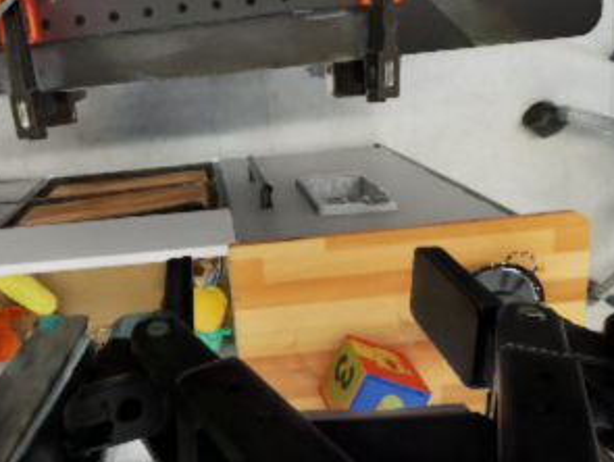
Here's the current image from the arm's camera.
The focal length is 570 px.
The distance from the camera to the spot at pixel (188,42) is 17in.
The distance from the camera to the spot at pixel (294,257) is 25in.
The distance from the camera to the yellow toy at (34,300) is 26in.
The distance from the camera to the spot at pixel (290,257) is 25in.
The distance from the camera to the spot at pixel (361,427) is 4in.
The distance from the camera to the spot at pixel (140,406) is 4in.
